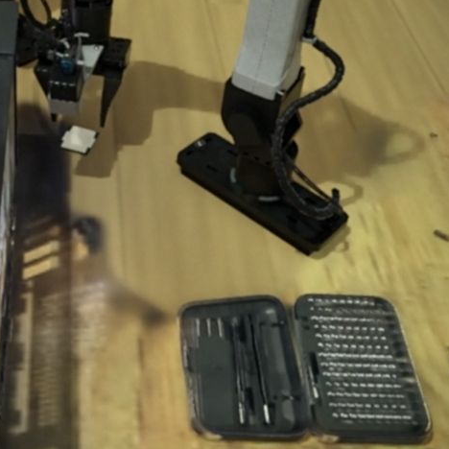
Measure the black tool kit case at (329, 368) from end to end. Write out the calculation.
Real size ≈ 22.0 cm
Edges: (181, 365), (417, 370)
Apparent size = √((417 - 181)² + (370 - 365)²) = 236 px
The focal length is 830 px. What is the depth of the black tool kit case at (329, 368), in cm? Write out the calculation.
Distance = focal length × real size / apparent size = 830 × 22.0 / 236 = 77.4 cm
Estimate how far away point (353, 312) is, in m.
0.819
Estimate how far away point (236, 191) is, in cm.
91.7
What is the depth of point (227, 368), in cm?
76.1
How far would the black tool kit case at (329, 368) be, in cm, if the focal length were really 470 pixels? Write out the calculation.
Distance = focal length × real size / apparent size = 470 × 22.0 / 236 = 43.8 cm
